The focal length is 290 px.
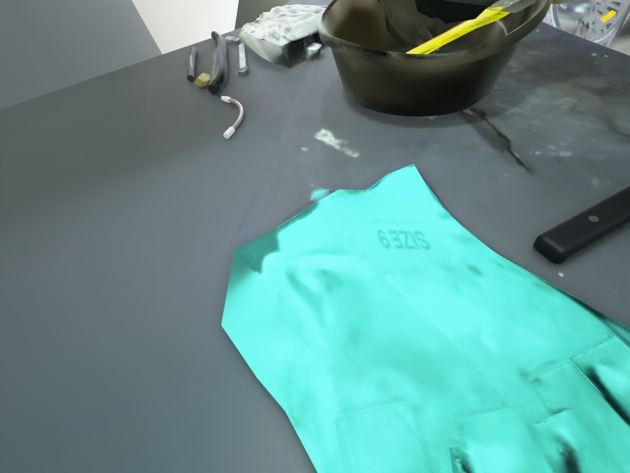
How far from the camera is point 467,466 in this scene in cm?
10.3

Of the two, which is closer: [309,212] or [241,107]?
[309,212]

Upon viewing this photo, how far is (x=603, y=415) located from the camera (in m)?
0.102

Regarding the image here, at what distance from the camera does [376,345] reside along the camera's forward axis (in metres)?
0.135

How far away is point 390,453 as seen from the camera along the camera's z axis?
0.104 metres

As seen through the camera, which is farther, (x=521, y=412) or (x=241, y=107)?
(x=241, y=107)

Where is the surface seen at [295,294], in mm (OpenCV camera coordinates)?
(-11, 33, 163)

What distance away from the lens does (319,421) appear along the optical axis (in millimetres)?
127

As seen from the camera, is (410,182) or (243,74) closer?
(410,182)

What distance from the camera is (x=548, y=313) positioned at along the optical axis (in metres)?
0.131

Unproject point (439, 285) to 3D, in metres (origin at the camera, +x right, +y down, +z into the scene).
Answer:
(0.064, 0.025, 0.151)

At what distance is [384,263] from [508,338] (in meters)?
0.067

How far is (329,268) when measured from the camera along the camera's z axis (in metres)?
0.171

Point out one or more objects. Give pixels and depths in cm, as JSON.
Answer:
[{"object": "black handled knife", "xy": [591, 233], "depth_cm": 15.0}, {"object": "dark curved bar", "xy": [220, 40], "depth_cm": 47.8}, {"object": "stained cream rag", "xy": [285, 35], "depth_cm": 37.2}]

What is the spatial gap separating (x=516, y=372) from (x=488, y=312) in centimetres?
2.7

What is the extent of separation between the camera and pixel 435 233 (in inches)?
7.07

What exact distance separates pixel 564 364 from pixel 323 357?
9.6 cm

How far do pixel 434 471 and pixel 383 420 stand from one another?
0.024 meters
